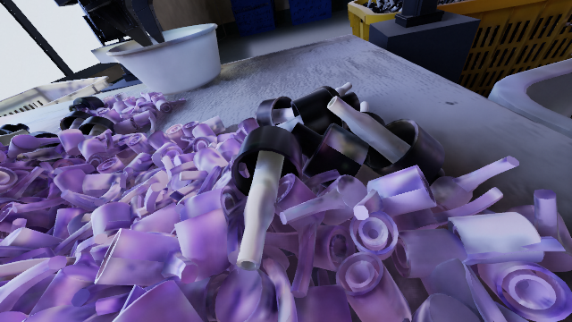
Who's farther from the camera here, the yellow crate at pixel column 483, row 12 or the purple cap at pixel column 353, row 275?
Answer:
The yellow crate is more distant.
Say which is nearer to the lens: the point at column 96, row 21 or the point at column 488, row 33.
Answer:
The point at column 96, row 21 is nearer the lens.
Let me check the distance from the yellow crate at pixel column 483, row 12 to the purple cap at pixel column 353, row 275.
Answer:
Best guess: 30.3 inches.
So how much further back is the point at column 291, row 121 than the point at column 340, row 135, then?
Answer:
Something like 1.0 inches.
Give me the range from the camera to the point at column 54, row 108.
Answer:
About 16.4 inches from the camera.
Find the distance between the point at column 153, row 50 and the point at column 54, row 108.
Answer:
About 13.3 inches apart.
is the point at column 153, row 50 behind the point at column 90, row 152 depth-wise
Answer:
Yes.
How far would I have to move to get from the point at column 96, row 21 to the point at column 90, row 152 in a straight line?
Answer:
~15.6 inches
